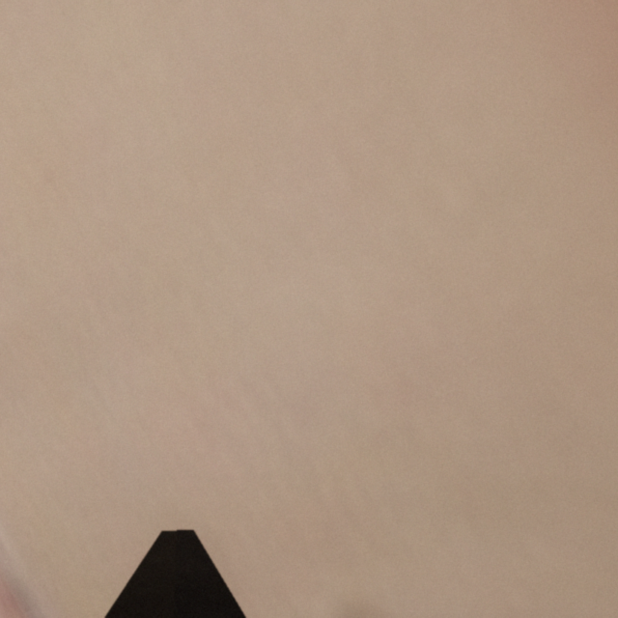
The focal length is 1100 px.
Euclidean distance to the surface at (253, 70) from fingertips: 43 millimetres
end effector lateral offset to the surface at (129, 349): 6 millimetres to the left
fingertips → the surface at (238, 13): 48 millimetres
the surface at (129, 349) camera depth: 126 millimetres
